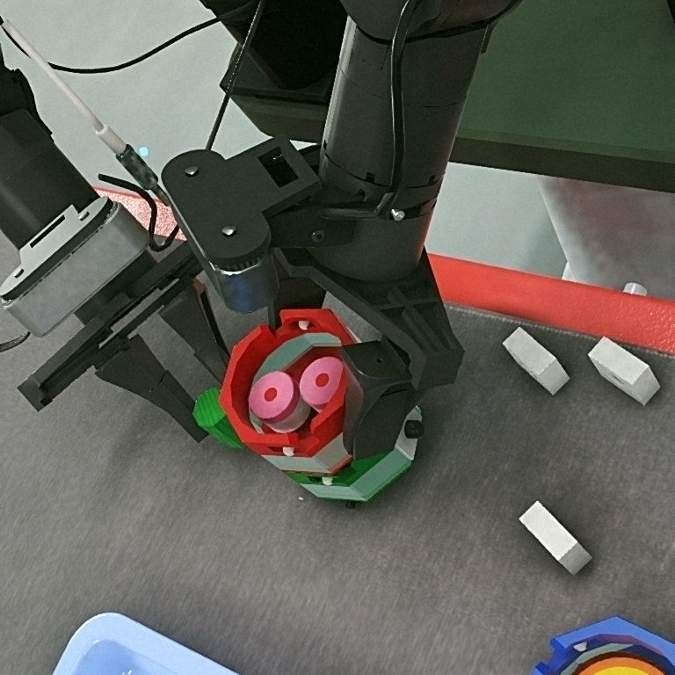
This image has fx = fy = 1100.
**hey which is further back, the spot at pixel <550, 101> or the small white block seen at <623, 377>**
spot at pixel <550, 101>

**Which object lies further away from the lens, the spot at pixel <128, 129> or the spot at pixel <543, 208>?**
spot at pixel <128, 129>

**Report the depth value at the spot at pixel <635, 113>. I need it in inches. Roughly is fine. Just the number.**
28

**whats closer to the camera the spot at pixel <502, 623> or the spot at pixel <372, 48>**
spot at pixel <372, 48>

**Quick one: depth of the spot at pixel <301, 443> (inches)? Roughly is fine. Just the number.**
22

